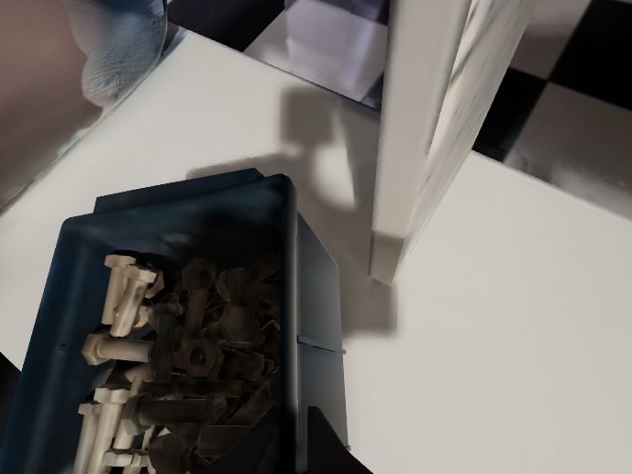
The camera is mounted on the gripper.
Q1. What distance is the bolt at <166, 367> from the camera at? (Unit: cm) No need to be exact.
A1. 14 cm

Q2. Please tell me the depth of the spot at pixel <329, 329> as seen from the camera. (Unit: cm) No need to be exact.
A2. 15 cm

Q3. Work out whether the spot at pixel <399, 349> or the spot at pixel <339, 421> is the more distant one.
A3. the spot at pixel <399, 349>

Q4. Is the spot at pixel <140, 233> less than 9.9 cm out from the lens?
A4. nope

